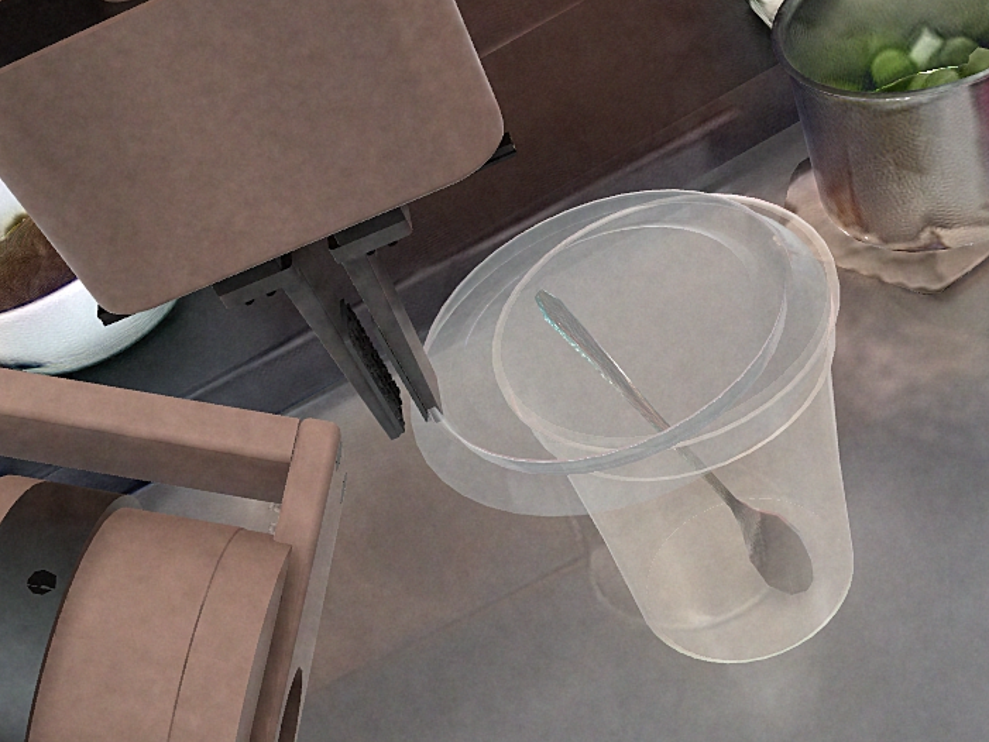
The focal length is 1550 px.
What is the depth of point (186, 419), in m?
0.25
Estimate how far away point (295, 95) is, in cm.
45.7
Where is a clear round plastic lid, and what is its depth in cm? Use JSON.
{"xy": [724, 298], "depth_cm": 55.0}
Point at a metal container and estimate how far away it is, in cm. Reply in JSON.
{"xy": [944, 147], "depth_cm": 78.5}
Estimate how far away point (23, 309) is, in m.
0.90
